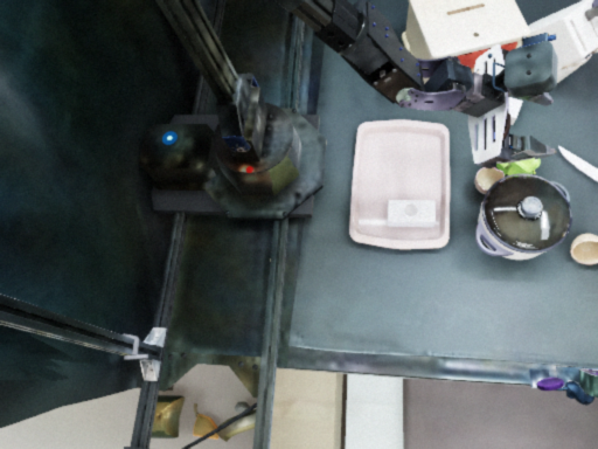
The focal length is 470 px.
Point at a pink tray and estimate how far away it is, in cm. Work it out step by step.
Location: (398, 161)
Edges: (353, 184), (449, 184)
Size in pixels = 449 - 353 = 96 px
Actual size ~ 15.0 cm
Depth = focal length * actual size / size in pixels = 470 * 15.0 / 96 = 73.4 cm
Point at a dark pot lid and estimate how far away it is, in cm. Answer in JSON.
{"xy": [516, 226], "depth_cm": 63.8}
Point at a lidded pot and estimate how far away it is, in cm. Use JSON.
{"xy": [500, 248], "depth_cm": 65.2}
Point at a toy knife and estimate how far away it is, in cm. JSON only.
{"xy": [584, 165], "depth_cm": 72.4}
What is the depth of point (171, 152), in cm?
74.8
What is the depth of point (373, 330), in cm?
67.9
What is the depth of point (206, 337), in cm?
70.7
